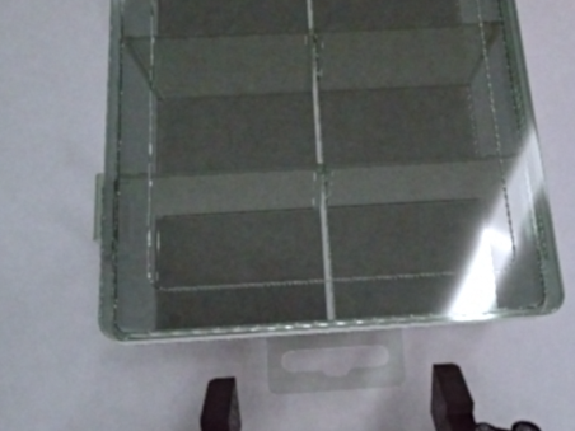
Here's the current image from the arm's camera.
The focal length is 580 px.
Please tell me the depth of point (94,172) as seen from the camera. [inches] approximately 9.1 inches
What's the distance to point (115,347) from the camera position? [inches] approximately 8.3 inches
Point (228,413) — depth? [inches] approximately 6.0 inches
